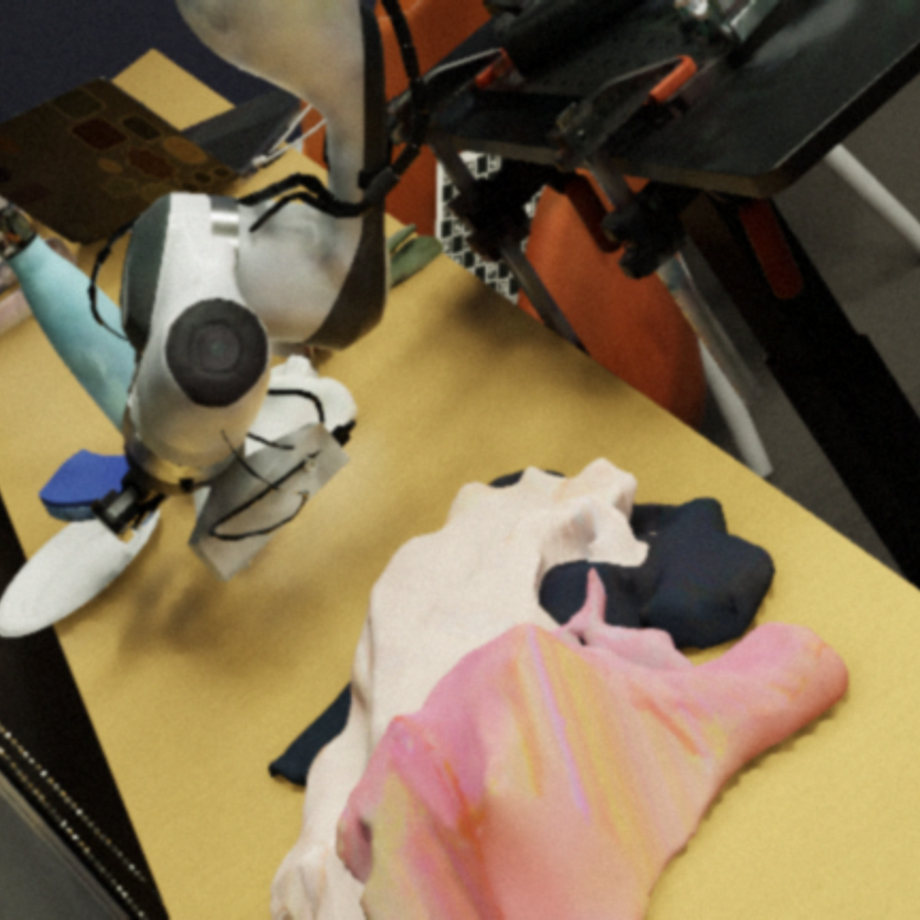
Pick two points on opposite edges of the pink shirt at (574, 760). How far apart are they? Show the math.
Physical size ≈ 16.3 cm
Endpoints: (461, 658), (677, 853)
Size in the image = √((677 − 461)² + (853 − 658)²) = 291 px
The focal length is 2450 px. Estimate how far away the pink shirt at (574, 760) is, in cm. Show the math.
Depth = focal length × physical size / size in the image = 2450 × 16.3 / 291 = 137.2 cm
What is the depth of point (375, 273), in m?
1.665
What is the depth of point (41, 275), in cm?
207.0
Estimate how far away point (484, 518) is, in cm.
154.6
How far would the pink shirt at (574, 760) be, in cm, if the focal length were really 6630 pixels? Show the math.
Depth = focal length × physical size / size in the image = 6630 × 16.3 / 291 = 371.4 cm
